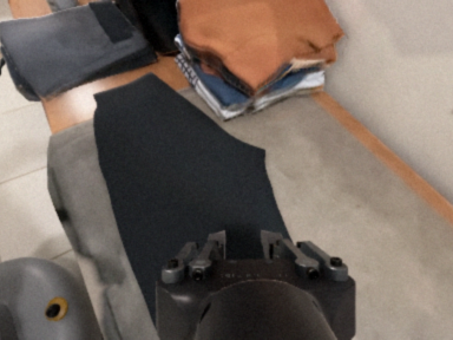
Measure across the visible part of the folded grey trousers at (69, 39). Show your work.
Real size ≈ 21.1 cm
Endpoints: (14, 66), (123, 14)
Size in the image = √((123 - 14)² + (66 - 14)²) = 121 px
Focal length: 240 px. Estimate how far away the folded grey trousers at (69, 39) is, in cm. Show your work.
Distance from the camera = focal length × real size / size in the image = 240 × 21.1 / 121 = 41.9 cm
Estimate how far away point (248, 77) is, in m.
0.340
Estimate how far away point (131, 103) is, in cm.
41.2
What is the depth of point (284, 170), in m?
0.367
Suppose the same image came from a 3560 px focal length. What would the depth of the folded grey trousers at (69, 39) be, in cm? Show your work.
Distance from the camera = focal length × real size / size in the image = 3560 × 21.1 / 121 = 620.8 cm
